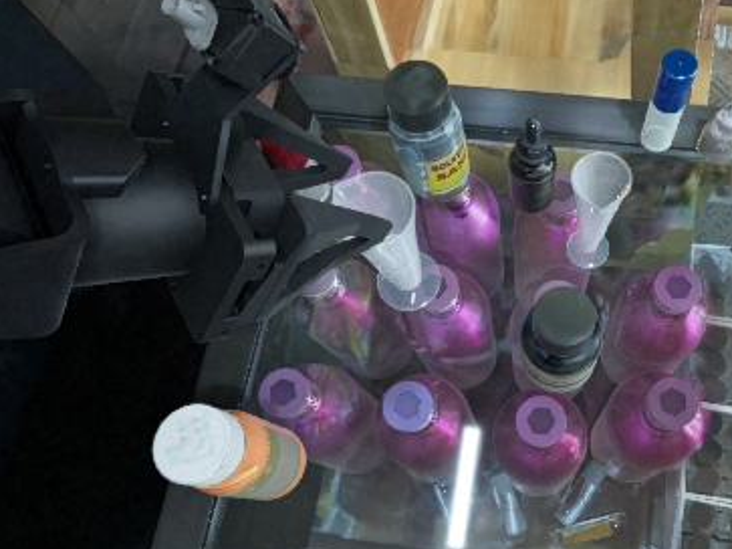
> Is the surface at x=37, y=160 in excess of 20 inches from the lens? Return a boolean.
false
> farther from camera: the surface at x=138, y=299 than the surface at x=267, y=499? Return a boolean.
true
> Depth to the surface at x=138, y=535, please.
It's 47.3 inches away.
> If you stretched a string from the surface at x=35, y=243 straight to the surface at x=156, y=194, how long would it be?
~1.9 inches
